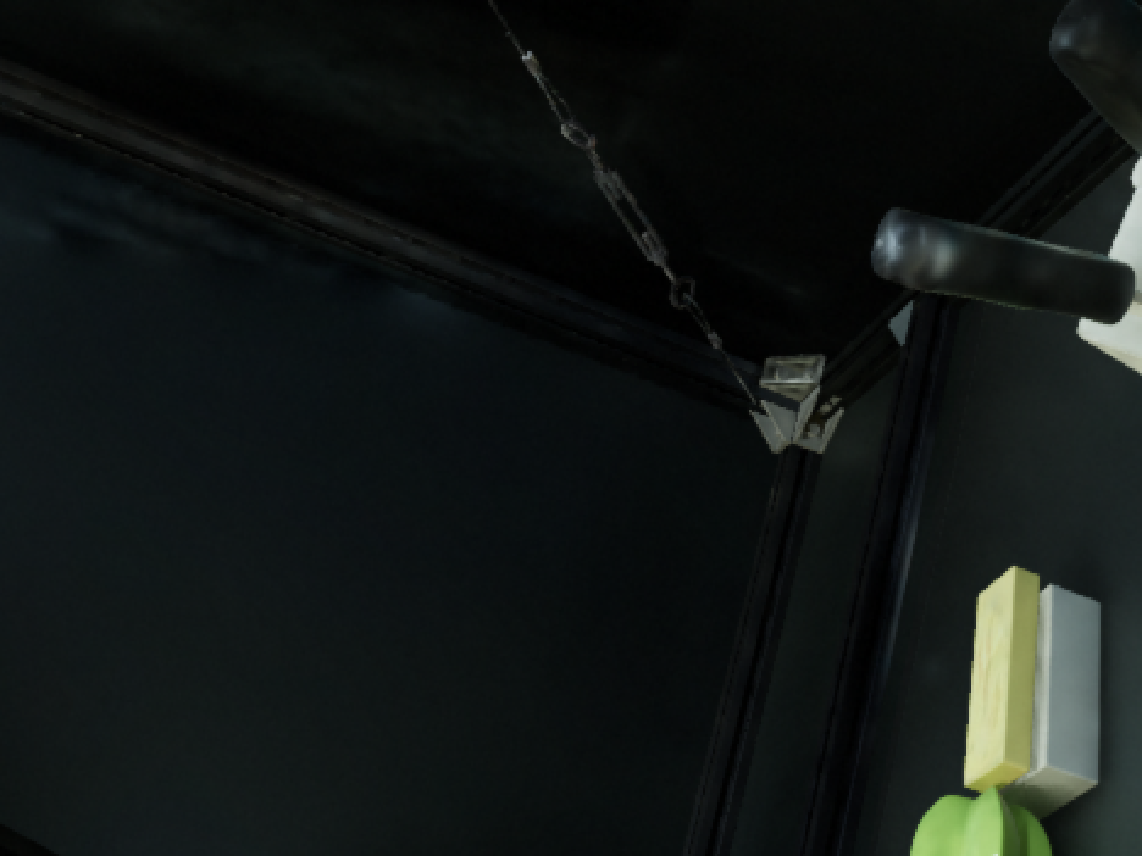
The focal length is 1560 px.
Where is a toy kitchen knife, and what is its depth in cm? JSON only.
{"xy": [1116, 35], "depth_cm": 25.1}
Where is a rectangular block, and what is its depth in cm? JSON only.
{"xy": [1070, 642], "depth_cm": 52.9}
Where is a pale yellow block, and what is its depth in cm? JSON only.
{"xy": [996, 764], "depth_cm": 50.3}
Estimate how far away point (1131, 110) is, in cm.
26.7
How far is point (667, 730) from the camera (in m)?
0.86
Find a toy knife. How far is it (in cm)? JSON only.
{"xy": [933, 259], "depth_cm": 24.6}
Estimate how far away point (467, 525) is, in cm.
84.3
